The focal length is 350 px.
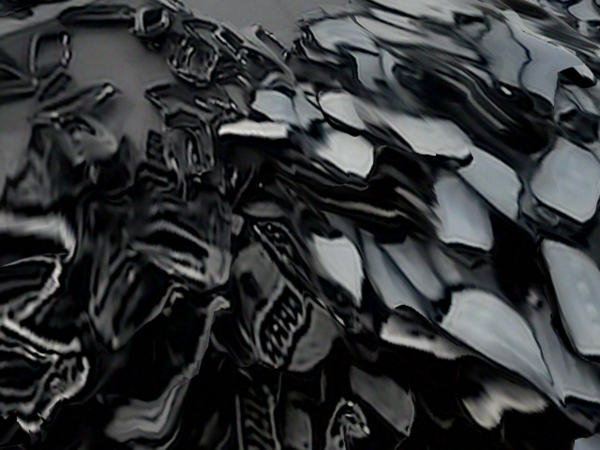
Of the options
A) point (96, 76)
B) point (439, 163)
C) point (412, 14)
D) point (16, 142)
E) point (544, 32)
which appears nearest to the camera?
point (439, 163)

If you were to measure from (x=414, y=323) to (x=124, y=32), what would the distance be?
0.350 m

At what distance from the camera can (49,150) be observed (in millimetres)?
222

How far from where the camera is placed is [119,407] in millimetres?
145

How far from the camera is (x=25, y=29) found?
293 mm

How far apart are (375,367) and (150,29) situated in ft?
1.076

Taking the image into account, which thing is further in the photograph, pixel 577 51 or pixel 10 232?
pixel 577 51

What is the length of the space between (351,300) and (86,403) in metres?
0.133

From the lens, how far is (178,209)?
209 millimetres

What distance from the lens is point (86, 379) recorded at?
14.0 cm

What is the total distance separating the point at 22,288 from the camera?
0.515 feet

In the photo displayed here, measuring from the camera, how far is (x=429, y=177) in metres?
0.201

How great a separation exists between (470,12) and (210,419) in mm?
317

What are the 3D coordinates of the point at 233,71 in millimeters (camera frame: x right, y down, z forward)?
(-61, -141, 317)

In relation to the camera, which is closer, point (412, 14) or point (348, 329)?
point (348, 329)

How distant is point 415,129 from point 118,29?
0.959 feet

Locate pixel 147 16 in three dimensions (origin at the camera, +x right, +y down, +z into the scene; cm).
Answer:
(-14.1, -19.3, 32.0)

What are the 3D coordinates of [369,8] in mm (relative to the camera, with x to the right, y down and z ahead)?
(77, -240, 383)

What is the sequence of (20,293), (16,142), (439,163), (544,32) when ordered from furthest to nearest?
(544,32)
(16,142)
(439,163)
(20,293)

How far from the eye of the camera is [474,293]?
0.556 feet

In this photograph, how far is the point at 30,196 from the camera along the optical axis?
18.9 cm

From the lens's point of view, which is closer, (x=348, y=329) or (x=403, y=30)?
(x=348, y=329)

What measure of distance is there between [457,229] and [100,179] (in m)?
0.207
